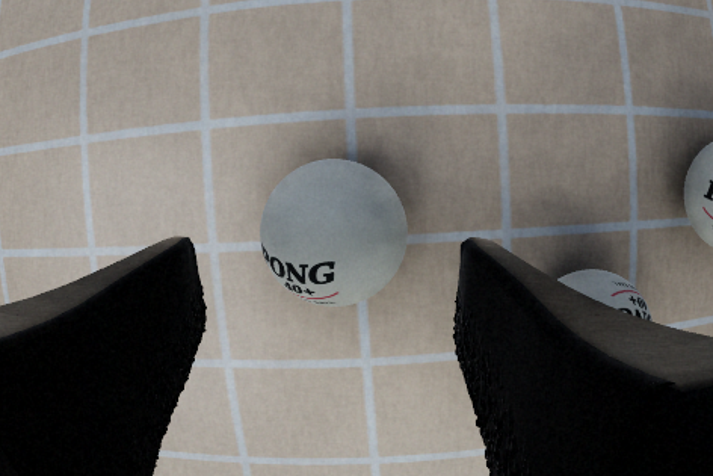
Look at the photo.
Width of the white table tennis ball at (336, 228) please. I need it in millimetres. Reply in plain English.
It's about 38 mm across.
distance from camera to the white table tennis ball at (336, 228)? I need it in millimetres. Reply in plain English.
It's roughly 110 mm from the lens.
